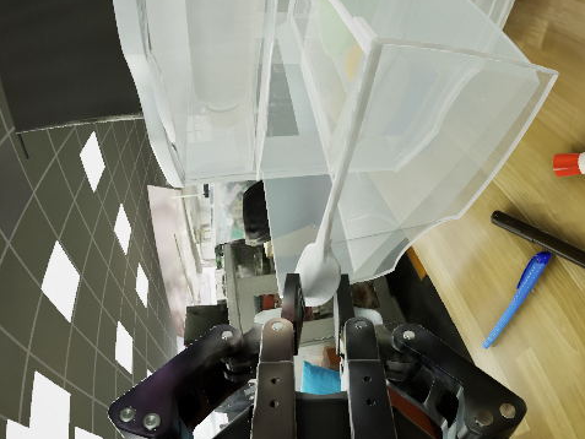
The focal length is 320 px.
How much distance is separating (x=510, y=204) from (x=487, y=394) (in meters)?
0.233

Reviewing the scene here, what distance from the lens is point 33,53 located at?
0.919 meters

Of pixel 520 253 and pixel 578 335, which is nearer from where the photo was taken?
pixel 578 335

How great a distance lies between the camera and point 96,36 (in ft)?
3.193

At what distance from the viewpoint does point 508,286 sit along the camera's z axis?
0.258m

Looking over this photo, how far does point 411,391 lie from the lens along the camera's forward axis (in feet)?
0.357

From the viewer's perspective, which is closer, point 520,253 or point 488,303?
point 520,253

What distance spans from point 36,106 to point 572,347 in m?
1.766

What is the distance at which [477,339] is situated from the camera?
304mm

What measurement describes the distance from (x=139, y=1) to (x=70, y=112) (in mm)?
1420

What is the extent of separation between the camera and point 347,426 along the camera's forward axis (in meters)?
0.079

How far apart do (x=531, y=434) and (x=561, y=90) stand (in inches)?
12.60

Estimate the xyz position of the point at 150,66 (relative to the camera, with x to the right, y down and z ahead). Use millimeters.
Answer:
(-86, -90, 165)

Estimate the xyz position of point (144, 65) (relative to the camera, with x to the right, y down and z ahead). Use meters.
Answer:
(-0.091, -0.093, 0.166)

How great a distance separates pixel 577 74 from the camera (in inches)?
6.09

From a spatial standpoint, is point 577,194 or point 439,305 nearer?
point 577,194

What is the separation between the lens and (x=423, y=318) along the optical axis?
5.649 ft
